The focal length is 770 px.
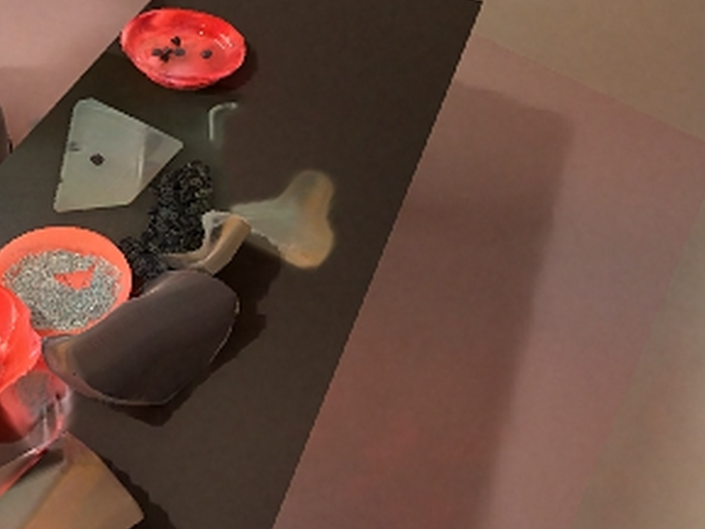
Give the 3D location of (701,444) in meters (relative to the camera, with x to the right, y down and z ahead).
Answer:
(0.534, 0.282, 1.272)

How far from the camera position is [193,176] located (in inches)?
48.48

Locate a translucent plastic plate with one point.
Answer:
(106,132)

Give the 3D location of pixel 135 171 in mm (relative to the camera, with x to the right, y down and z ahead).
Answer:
(-359, -152, 1228)

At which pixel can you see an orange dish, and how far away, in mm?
[98, 247], 1106 mm

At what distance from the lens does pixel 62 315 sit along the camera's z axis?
1.032m

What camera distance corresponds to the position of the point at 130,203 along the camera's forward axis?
1.189m

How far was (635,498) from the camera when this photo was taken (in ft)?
4.641

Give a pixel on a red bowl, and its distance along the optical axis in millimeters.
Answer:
(154, 28), 1441 millimeters

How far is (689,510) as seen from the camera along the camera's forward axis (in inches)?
45.76

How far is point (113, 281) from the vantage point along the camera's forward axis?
1.080 m

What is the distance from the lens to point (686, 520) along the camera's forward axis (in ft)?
3.772

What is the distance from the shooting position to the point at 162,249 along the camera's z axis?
113.2 centimetres

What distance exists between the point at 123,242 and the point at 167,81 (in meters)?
0.362
